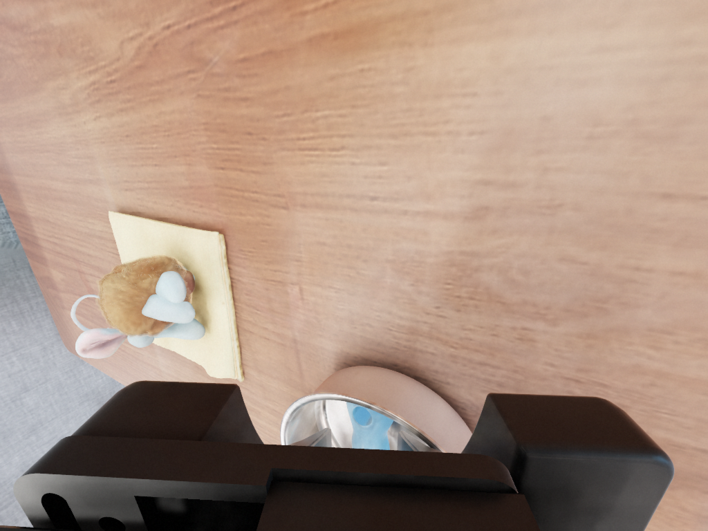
Prompt: Depth to the spot at <371, 203>, please.
a) 11.8 centimeters
b) 6.0 centimeters
c) 23.1 centimeters
Response: a) 11.8 centimeters

Prompt: What is the depth value of the spot at <104, 247>?
a) 11.4 centimeters
b) 23.3 centimeters
c) 47.9 centimeters
Response: b) 23.3 centimeters

Prompt: How far is the spot at <374, 136> from where the picture was taken?
a) 10.9 centimeters
b) 23.3 centimeters
c) 50.0 centimeters
Response: a) 10.9 centimeters

Prompt: Please tell me the depth of the spot at <665, 151> as seen from the camera.
a) 7.6 centimeters
b) 3.6 centimeters
Response: a) 7.6 centimeters

